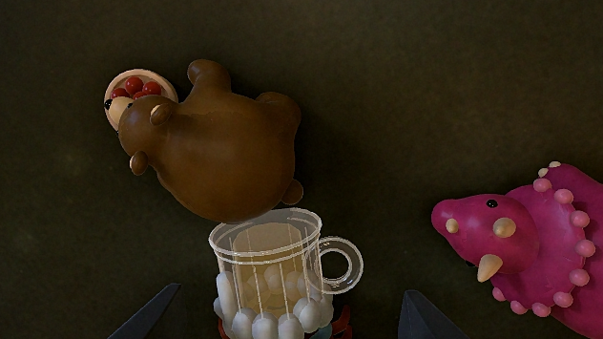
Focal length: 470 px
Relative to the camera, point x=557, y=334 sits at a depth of 12.8 centimetres.
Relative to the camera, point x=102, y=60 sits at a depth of 10.7 centimetres.
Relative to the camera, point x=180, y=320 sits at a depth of 10.5 centimetres.
